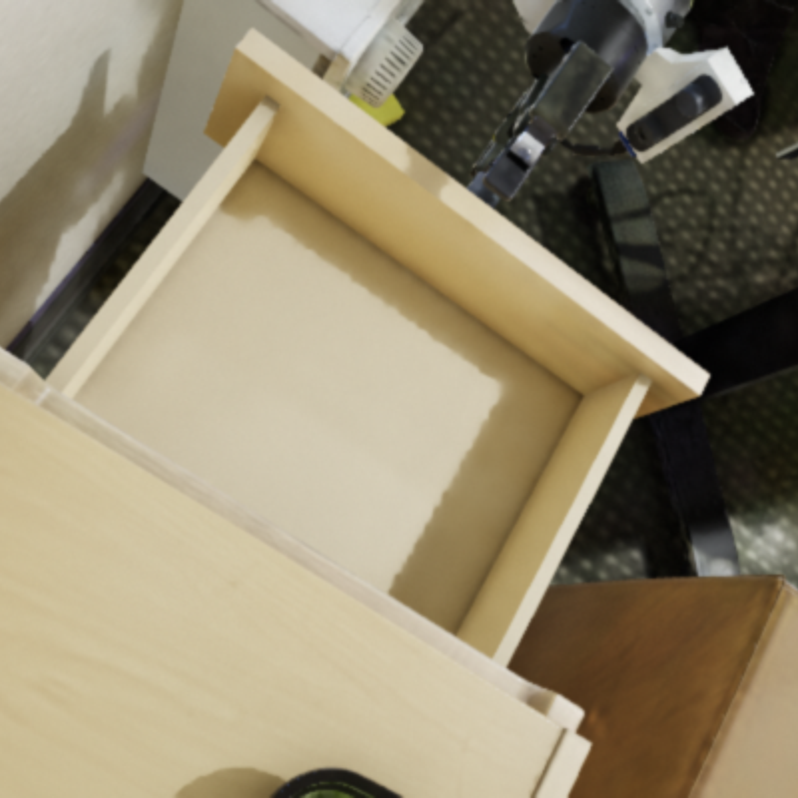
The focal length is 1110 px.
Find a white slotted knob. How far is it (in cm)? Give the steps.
Location: (366, 84)
Endpoints: (360, 97), (408, 30)
Apparent size = sqrt((408 - 360)**2 + (97 - 30)**2) = 82 px
True size ~ 6.1 cm
Depth = focal length * true size / apparent size = 1110 * 6.1 / 82 = 82.6 cm
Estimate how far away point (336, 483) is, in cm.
78.0
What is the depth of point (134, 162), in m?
1.067
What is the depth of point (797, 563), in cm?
161.0
